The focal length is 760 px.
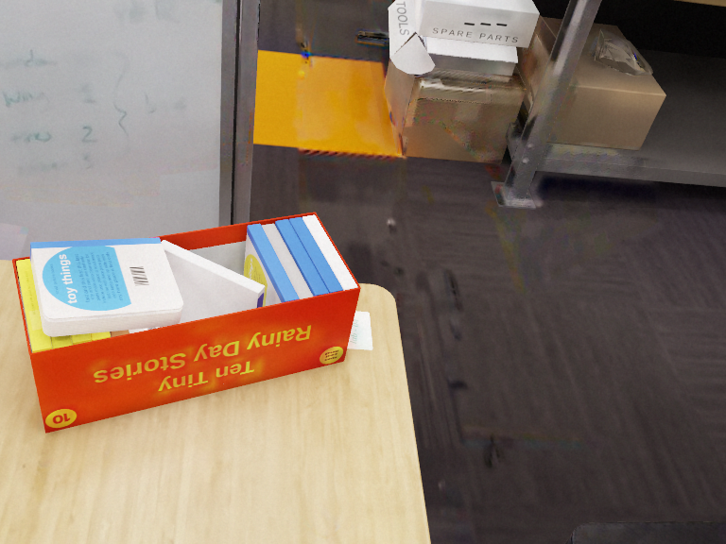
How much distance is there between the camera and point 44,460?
584mm

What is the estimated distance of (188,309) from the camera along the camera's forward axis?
0.671m

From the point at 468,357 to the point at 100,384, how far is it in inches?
52.51

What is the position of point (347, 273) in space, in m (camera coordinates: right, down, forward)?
(-0.013, 0.001, 0.653)

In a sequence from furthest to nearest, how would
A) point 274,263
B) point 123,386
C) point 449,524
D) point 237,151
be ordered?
point 449,524 → point 237,151 → point 274,263 → point 123,386

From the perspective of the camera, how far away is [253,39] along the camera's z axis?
114.0 cm

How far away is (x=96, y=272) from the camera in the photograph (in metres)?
0.581

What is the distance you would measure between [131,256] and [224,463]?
182mm

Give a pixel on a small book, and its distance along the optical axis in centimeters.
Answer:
[296,278], 64.1 centimeters

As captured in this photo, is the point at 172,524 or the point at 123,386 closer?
the point at 172,524

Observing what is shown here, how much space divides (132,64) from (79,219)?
314 mm

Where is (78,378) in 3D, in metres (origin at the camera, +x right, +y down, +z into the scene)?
(-0.216, 0.081, 0.573)

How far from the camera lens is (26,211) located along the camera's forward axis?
4.148 ft

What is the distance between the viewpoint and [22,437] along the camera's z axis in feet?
1.951

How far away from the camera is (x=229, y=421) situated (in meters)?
0.638

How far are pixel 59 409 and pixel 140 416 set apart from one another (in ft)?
0.219

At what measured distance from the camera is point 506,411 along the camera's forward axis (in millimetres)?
1733

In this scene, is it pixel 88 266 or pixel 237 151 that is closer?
pixel 88 266
